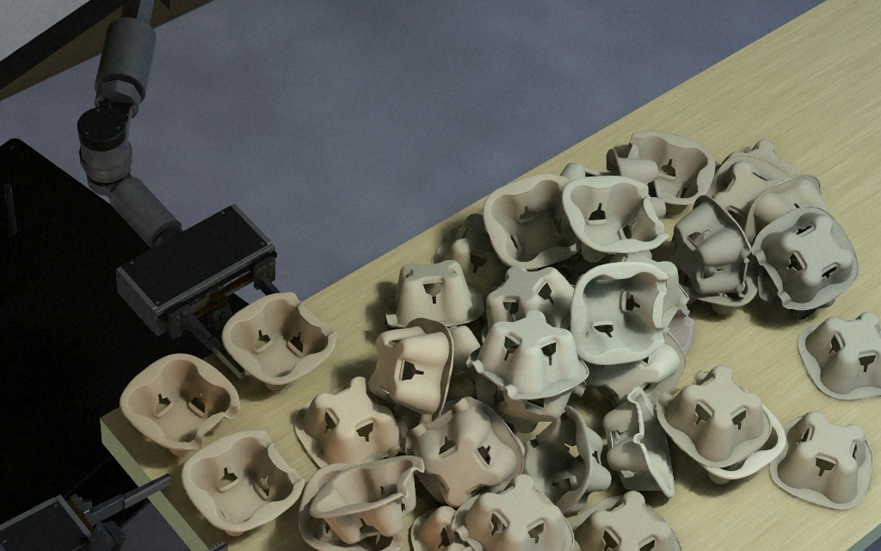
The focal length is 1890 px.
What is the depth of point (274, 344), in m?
2.068
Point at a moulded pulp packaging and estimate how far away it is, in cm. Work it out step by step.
Location: (446, 484)
Opposite edges: (419, 479), (508, 426)
Size in the image = sqrt((508 - 419)^2 + (479 - 426)^2) = 104 px
Real size: about 10.9 cm
Depth = focal length * real size / size in the image = 1890 * 10.9 / 104 = 198.1 cm
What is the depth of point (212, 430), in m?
1.984
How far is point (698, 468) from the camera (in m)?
2.017
